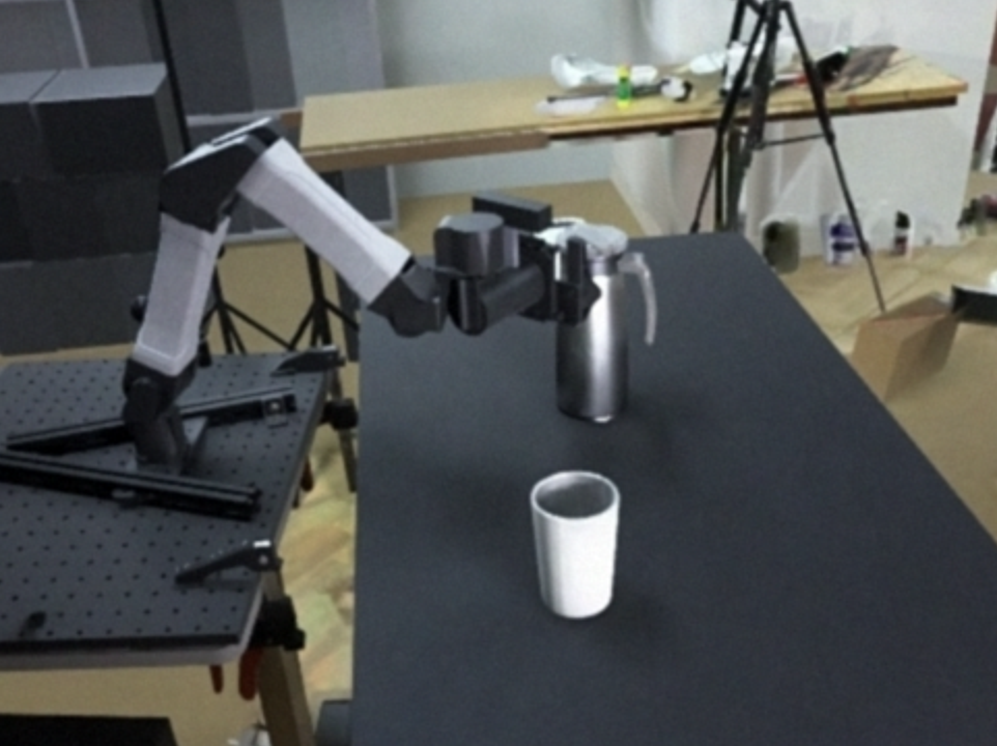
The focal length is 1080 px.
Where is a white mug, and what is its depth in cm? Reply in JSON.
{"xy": [585, 525], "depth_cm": 101.2}
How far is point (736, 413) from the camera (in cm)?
141.2
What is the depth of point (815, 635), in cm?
104.7
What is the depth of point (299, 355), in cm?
155.4
